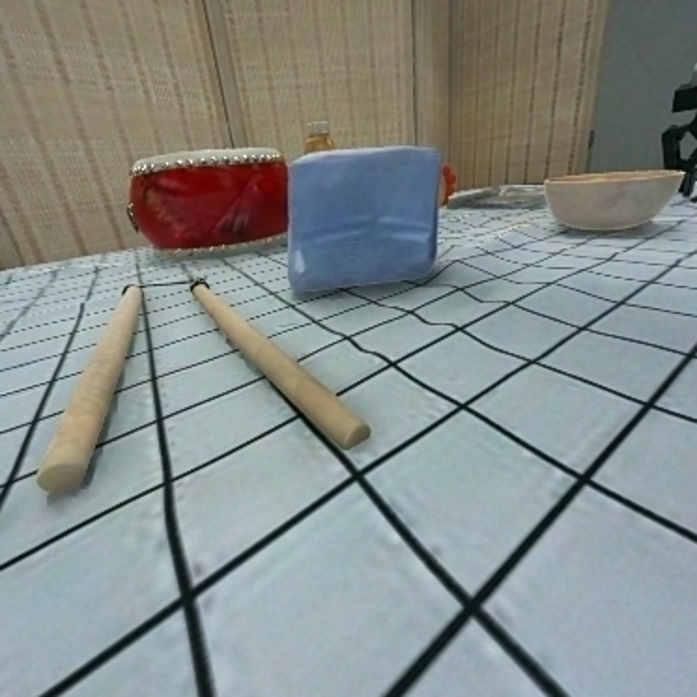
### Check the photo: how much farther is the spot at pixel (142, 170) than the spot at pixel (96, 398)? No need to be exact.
Approx. 22 cm

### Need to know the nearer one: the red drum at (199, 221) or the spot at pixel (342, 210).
The spot at pixel (342, 210)

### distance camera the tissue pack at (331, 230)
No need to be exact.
Approx. 22 cm

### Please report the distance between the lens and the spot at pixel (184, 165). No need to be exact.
Approx. 34 cm

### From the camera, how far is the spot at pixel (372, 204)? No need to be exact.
Approx. 21 cm

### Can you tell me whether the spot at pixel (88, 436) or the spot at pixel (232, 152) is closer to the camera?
The spot at pixel (88, 436)

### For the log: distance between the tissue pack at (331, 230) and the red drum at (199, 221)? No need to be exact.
Approx. 23 cm

